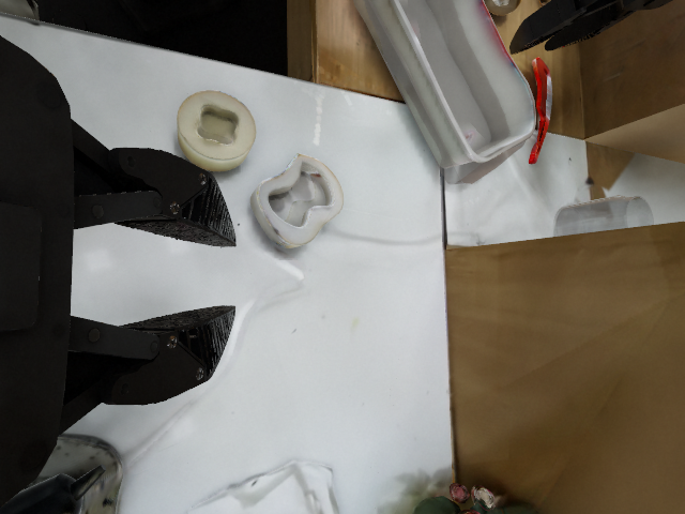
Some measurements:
Question: Which is closer to the camera if you compare the white silicone mold at pixel 288,197 and the spot at pixel 41,458?
Answer: the spot at pixel 41,458

Question: Tell which is farther away: the spot at pixel 196,15 or the cream silicone mold at pixel 214,145.
Answer: the spot at pixel 196,15

Question: Seen from the camera, which is farther off, the spot at pixel 107,387 or the rectangular open container at pixel 469,84?
Answer: the rectangular open container at pixel 469,84

Question: what is distance of the spot at pixel 93,177 to the camera
Answer: 0.104 m

Question: Report the depth value at the spot at pixel 75,146.
Answer: 0.093 m

Question: Tell me the distance from the viewpoint to the spot at pixel 583,15.
Answer: 0.370 m

Question: Now find how far the cream silicone mold at pixel 214,145 is from the spot at pixel 196,15.
Answer: 0.678 m

